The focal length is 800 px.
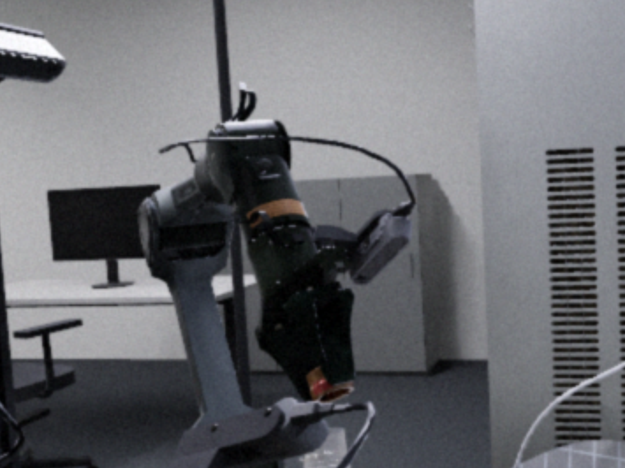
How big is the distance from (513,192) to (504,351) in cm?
25.5

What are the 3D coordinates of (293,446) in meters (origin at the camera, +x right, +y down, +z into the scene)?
(-0.010, 0.117, 0.447)

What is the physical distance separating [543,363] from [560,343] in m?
0.042

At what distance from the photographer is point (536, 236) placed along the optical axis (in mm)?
1231

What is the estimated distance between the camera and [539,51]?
120.8 centimetres

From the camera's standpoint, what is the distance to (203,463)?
1.509ft

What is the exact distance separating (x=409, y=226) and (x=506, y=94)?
642 millimetres

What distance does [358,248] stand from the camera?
70.7cm

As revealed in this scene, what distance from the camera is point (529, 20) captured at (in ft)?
3.969

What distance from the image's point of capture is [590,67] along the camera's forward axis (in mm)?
1187

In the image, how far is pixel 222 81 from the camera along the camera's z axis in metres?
1.534

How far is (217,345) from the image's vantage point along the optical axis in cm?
92.7

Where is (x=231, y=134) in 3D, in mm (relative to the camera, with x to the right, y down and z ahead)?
(-68, -85, 703)

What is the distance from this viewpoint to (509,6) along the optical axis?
121.7cm

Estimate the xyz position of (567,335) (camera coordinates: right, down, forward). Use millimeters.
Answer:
(402, 160, 1228)
